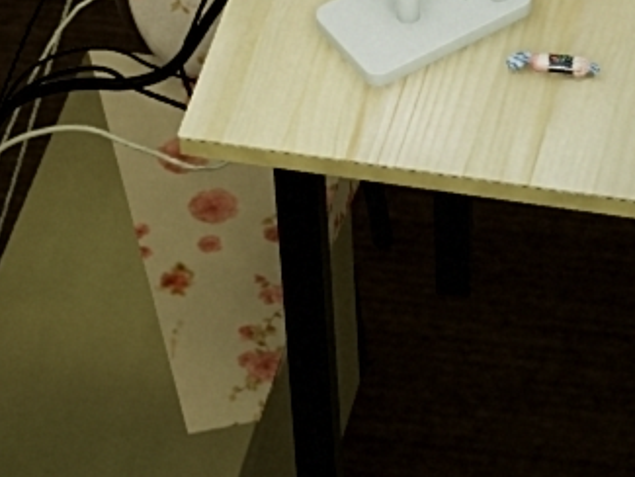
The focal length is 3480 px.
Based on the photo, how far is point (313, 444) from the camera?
2622mm

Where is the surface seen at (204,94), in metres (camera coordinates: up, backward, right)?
(0.097, -2.350, -0.077)

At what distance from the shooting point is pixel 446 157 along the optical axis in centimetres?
230.0

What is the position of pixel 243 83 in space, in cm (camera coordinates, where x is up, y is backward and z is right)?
(10.5, -235.6, -5.0)

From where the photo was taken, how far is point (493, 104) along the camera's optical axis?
2331 millimetres

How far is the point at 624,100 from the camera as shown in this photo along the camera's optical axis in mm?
2329

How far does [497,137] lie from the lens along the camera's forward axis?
7.580ft

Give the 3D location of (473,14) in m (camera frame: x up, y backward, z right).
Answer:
(0.153, -2.370, 0.107)

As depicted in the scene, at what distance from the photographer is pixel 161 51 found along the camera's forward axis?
2835mm

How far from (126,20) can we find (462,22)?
562 mm

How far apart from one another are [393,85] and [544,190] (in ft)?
0.45

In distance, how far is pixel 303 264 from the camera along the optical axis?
97.34 inches

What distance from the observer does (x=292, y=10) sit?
7.878ft

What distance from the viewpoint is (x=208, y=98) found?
2.35 m
